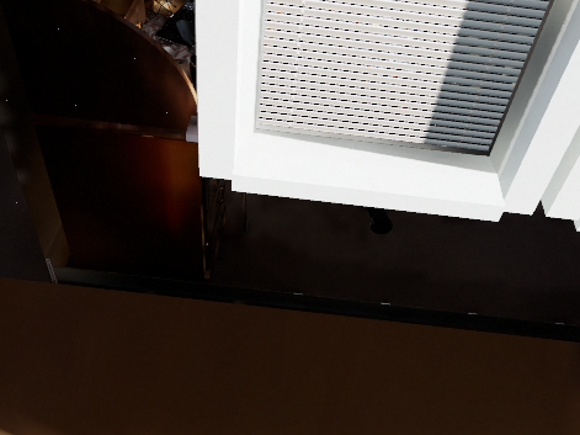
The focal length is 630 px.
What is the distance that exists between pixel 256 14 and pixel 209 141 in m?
0.331

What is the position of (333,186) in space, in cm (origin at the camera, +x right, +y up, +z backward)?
(11.1, 7.9, -161.8)

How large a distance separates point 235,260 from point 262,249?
0.121m

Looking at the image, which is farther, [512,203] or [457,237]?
[457,237]

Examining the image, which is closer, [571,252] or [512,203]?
[512,203]

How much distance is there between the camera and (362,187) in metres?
1.623

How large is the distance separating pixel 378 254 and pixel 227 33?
1385 millimetres

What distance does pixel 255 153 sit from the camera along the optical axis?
167.9 cm

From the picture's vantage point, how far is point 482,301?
2.395 m

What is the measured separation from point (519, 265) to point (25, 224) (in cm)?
198.3

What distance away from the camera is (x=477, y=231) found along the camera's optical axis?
265.2 centimetres

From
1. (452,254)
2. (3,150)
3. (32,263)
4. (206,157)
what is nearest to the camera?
(206,157)

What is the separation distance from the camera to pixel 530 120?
4.972ft

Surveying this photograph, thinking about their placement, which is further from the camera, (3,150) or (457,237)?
(3,150)

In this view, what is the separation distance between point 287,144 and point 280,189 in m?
0.126

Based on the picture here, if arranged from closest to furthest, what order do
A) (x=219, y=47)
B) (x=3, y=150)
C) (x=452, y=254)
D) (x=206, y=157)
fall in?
(x=219, y=47) → (x=206, y=157) → (x=452, y=254) → (x=3, y=150)

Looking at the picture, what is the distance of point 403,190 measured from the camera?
163.1 cm

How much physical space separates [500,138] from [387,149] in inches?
11.50

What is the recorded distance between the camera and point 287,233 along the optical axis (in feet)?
8.426

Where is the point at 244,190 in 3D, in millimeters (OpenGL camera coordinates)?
(-119, 71, -1651)

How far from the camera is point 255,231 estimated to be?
2566 mm

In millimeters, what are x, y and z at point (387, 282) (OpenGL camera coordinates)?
(377, -253, -2426)

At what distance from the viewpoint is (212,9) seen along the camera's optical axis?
130.9 centimetres
